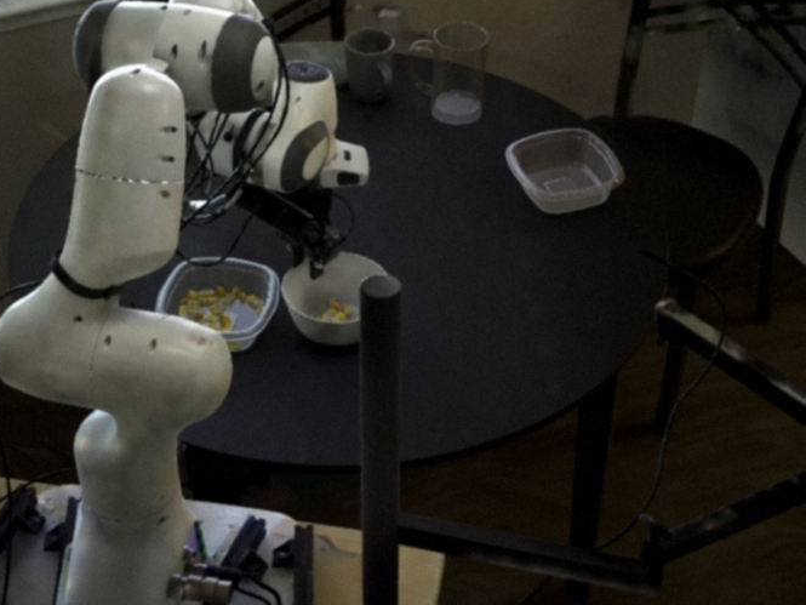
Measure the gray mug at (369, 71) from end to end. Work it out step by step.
Actual size ≈ 13.3 cm
Endpoints: (369, 27), (369, 101)
Apparent size = 101 − 27 = 74 px
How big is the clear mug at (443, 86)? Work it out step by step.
Actual size ≈ 17.3 cm
Endpoints: (440, 121), (450, 23)
Apparent size = √((450 − 440)² + (121 − 23)²) = 99 px
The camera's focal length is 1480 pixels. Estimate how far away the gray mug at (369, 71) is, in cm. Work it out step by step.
Distance = focal length × actual size ÷ apparent size = 1480 × 13.3 ÷ 74 = 266.0 cm
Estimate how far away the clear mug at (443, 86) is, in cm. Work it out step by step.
Distance = focal length × actual size ÷ apparent size = 1480 × 17.3 ÷ 99 = 258.6 cm
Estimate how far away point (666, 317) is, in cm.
146.6
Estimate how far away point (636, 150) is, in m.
3.049
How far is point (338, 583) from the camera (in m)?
1.789
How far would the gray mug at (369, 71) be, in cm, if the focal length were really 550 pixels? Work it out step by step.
Distance = focal length × actual size ÷ apparent size = 550 × 13.3 ÷ 74 = 98.9 cm
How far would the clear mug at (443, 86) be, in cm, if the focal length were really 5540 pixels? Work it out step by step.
Distance = focal length × actual size ÷ apparent size = 5540 × 17.3 ÷ 99 = 968.1 cm
